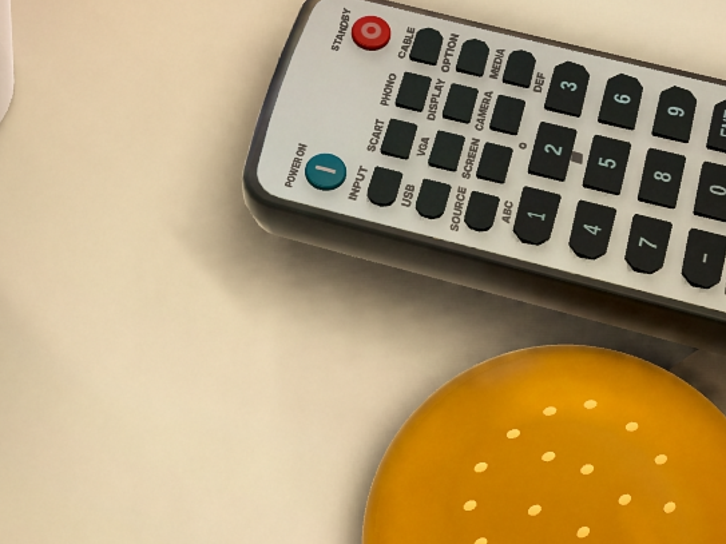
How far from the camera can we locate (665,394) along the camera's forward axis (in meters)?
0.26

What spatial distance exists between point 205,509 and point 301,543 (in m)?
0.02

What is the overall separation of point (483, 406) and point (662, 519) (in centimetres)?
3.5

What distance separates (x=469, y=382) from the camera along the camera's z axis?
26.5 cm

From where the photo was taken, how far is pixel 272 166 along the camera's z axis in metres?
0.27

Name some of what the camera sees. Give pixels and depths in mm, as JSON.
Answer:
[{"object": "remote control", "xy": [447, 177], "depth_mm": 267}, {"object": "round toy", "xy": [518, 469], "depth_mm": 254}]

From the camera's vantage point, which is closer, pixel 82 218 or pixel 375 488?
pixel 375 488

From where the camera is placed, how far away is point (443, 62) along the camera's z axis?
0.28 m

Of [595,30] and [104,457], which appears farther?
[595,30]

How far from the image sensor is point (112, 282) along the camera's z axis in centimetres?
28.3

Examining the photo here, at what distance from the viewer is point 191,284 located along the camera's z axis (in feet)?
0.93

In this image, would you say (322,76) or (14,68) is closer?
(322,76)

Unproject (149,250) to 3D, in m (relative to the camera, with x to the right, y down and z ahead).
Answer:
(-0.041, -0.004, 0.286)

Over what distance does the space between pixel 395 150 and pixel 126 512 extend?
0.08 m

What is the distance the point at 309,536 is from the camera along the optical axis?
26.8 cm

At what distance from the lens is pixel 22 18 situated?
0.990 feet

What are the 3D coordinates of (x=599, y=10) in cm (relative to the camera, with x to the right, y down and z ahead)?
(4.7, -5.3, 30.6)

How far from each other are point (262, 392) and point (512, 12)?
0.306ft
